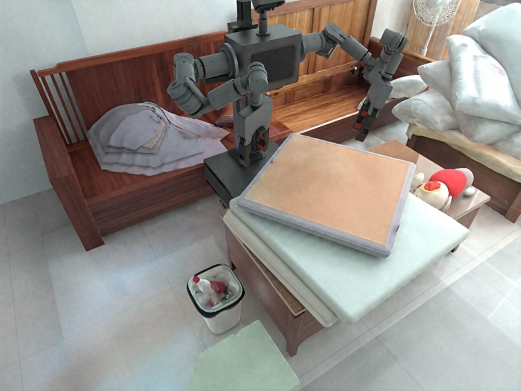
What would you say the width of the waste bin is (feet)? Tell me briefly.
Best guess: 0.8 feet.
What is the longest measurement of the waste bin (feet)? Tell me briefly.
close to 1.1 feet
